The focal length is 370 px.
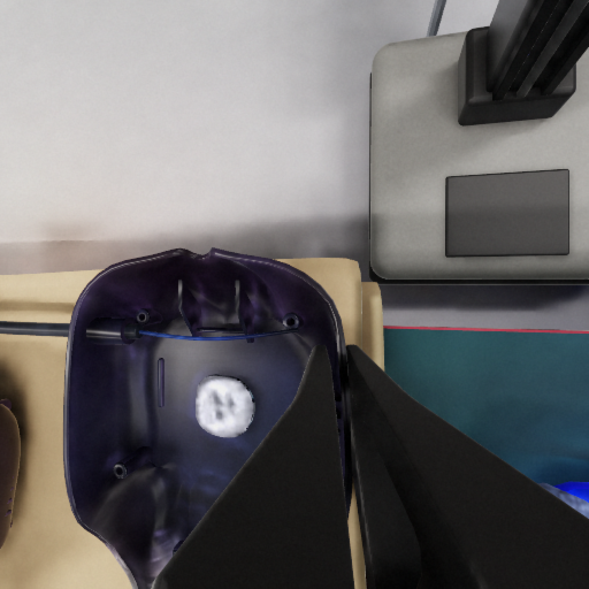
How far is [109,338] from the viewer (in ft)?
0.405

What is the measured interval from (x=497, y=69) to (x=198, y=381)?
0.640 metres

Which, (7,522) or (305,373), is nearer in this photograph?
(305,373)

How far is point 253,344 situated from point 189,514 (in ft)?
0.222

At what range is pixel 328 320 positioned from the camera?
10.8cm

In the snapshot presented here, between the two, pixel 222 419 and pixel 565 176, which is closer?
pixel 222 419

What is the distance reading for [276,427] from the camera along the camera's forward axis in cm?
6.2

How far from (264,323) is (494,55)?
0.645 metres

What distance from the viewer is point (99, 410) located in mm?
131

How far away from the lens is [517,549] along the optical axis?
39 mm

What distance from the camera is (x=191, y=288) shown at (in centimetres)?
13.0

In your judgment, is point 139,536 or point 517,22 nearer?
point 139,536

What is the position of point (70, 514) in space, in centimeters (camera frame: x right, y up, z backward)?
(-10.1, -10.0, -17.0)

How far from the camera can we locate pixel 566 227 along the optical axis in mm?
642

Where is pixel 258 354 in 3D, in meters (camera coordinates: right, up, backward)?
(-0.012, -0.021, -0.128)

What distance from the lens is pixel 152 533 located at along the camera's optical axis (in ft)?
0.442

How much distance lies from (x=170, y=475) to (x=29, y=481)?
9.0cm
